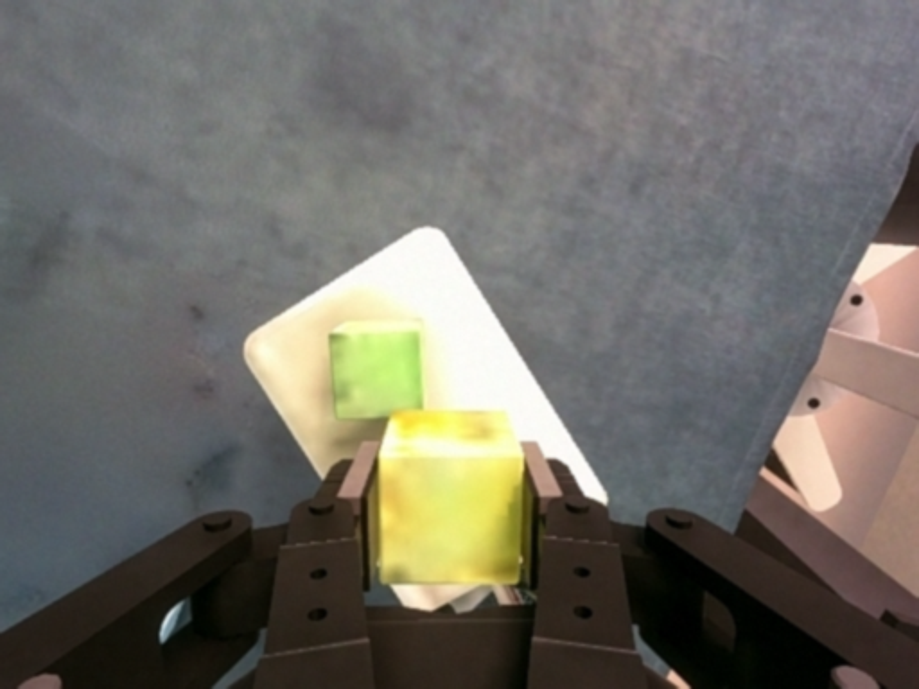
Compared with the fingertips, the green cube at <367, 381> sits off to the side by 3.2 centimetres left.
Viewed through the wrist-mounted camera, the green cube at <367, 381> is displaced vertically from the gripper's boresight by 1.1 centimetres up.
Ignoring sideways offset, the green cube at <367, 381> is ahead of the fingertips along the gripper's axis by 6.8 centimetres.
